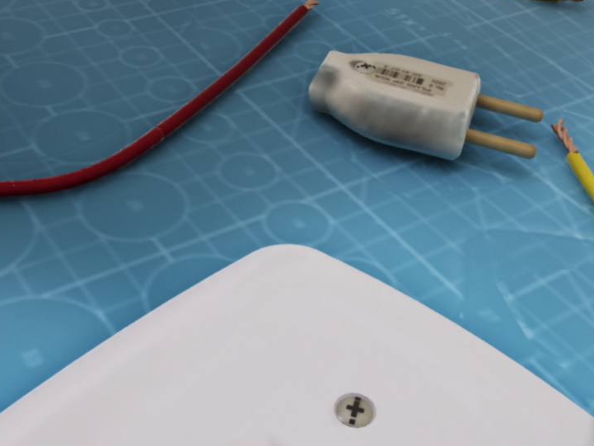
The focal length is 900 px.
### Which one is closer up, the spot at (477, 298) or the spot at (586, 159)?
spot at (477, 298)

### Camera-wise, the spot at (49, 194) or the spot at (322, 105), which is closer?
spot at (49, 194)

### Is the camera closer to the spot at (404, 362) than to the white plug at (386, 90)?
Yes

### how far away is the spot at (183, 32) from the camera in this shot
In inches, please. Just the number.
11.1

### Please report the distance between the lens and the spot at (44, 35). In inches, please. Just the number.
10.7

